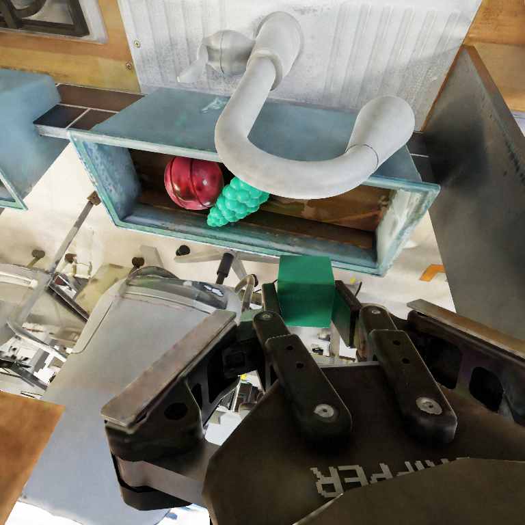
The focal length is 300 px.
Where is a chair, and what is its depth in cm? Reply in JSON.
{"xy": [46, 301], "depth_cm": 128.0}
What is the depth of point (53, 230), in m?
1.667
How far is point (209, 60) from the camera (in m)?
0.260
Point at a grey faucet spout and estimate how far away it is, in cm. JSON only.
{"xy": [282, 176], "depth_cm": 14.9}
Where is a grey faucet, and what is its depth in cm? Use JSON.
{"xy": [221, 54], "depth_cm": 25.0}
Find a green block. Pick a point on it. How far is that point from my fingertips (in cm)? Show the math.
Where the fingertips would meet: pixel (301, 295), depth ≈ 17.3 cm
Green block: pixel (310, 288), depth ≈ 15.0 cm
Forward = object depth - fingertip depth = 15.0 - 17.3 = -2.3 cm
Right of the fingertips ≈ 0.1 cm
Down from the fingertips ≈ -0.6 cm
Total distance = √(forward² + right² + down²) = √((-2.3)² + 0.1² + (-0.6)²) = 2.4 cm
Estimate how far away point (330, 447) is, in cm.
6.7
